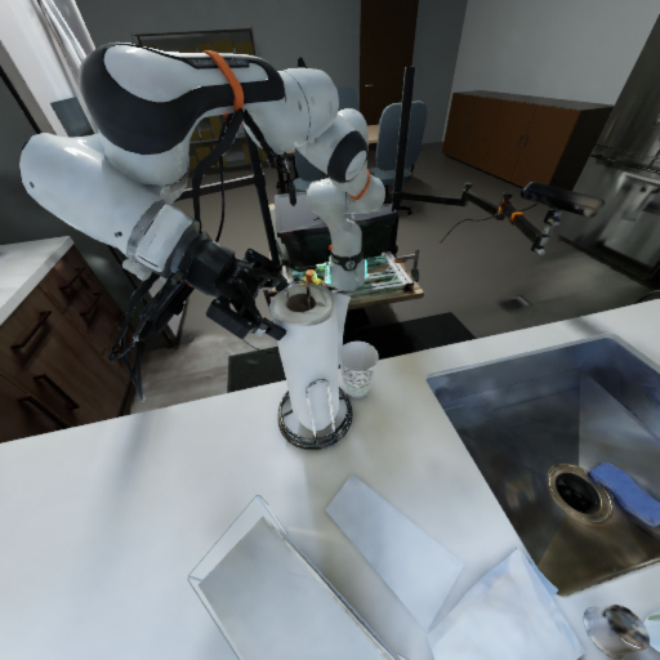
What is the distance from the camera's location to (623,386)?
79.3 cm

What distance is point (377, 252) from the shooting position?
1.388 m

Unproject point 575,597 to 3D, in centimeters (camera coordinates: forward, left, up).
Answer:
(41.7, -35.3, -38.5)

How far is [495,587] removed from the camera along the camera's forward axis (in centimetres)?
41.4

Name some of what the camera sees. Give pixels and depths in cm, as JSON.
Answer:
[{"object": "patterned paper cup", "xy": [365, 361], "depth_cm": 67.6}, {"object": "black wire paper towel holder", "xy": [303, 447], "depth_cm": 58.9}, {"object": "blue sponge", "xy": [619, 482], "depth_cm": 65.6}]

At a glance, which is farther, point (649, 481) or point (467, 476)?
point (649, 481)

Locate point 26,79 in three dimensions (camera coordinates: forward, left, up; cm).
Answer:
(109.1, 114.3, 94.4)

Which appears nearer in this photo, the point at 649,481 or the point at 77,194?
the point at 77,194

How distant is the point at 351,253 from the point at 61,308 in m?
1.314

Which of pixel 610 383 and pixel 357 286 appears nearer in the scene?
pixel 610 383

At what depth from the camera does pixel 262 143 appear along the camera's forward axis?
0.432 m

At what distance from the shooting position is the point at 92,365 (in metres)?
1.416

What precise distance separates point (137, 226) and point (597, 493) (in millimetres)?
1028

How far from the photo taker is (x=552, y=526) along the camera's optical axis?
62.0 cm

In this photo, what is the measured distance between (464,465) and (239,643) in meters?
0.445

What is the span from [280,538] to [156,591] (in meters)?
0.283

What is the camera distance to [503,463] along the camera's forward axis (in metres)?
0.717

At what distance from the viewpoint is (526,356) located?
2.580 ft
